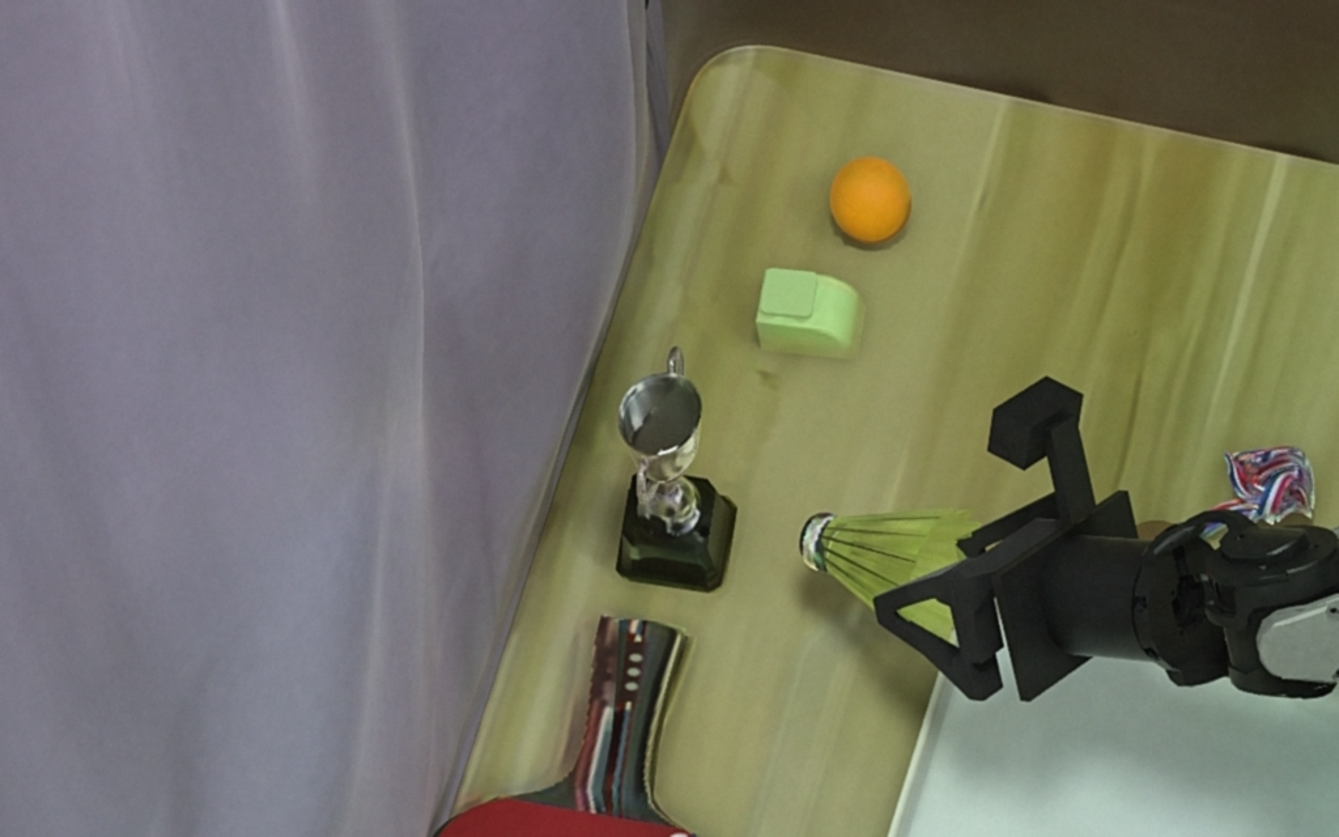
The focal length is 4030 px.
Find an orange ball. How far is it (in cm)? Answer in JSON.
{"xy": [859, 186], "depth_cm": 214.6}
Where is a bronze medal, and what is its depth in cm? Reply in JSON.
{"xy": [1291, 489], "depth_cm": 205.8}
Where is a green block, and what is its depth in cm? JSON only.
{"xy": [817, 323], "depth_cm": 213.2}
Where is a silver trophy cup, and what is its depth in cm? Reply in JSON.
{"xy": [687, 515], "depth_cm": 205.6}
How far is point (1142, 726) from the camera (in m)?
2.025
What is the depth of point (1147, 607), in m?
1.852
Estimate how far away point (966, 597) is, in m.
1.894
